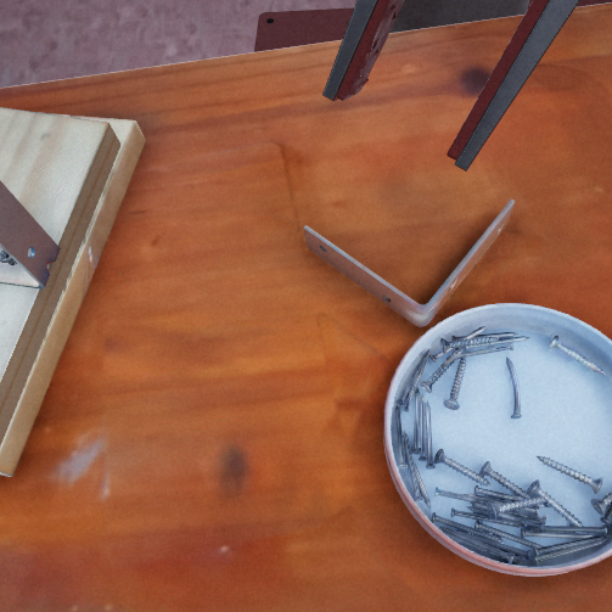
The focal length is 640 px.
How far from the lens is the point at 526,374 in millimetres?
246

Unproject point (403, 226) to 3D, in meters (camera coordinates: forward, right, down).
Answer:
(0.283, 0.043, -0.035)

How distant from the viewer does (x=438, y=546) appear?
0.225 metres

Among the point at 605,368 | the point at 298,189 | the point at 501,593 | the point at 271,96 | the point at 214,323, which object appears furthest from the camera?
the point at 271,96

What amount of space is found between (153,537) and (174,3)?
5.323ft

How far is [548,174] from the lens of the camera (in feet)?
0.938

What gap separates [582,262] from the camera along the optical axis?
0.266 m

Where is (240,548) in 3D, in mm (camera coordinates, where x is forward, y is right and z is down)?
(232, -24, 87)

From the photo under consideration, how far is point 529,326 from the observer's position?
0.833 feet

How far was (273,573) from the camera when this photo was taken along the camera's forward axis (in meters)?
0.228

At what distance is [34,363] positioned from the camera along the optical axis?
0.841ft

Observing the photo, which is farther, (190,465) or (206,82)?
(206,82)

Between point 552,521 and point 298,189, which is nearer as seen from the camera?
point 552,521

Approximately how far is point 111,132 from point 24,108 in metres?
0.084

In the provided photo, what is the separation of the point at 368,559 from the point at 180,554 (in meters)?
0.068

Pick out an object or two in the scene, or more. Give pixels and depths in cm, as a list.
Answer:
- white screw bowl [552, 400]: 24.1 cm
- nail [555, 528]: 22.0 cm
- small wooden board [43, 359]: 26.1 cm

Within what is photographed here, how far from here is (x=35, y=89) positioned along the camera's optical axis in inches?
13.60

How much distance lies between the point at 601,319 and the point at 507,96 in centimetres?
13.2
